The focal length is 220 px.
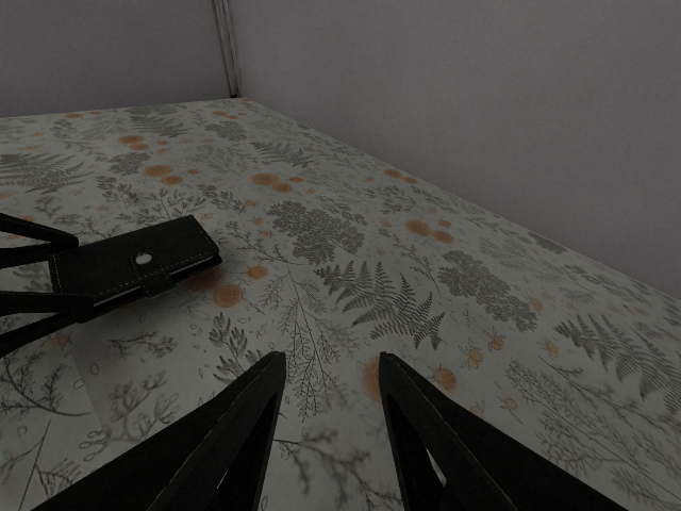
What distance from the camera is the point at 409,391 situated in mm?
62

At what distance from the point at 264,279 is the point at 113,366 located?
135mm

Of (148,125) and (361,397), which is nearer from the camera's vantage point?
(361,397)

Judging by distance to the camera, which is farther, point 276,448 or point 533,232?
point 533,232

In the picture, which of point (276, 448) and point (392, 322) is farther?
point (392, 322)

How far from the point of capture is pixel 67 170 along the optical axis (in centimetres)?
33.8

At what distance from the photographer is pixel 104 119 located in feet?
1.558

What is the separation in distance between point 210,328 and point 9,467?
0.123 metres

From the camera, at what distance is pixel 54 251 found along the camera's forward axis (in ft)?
0.595

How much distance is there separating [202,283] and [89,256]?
8.5 centimetres

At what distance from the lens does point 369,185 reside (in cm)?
42.8

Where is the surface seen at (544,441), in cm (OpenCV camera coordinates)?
(16.5, 15.1, 17.9)

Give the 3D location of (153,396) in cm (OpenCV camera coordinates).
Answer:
(-14.1, 10.6, 16.6)

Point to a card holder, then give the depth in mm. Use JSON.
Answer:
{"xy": [142, 253], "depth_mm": 185}

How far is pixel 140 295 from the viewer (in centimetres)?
18.0

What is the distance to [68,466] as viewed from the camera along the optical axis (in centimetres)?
13.7

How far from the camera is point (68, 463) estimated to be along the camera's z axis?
13.8 centimetres

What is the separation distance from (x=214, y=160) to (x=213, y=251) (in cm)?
30.4
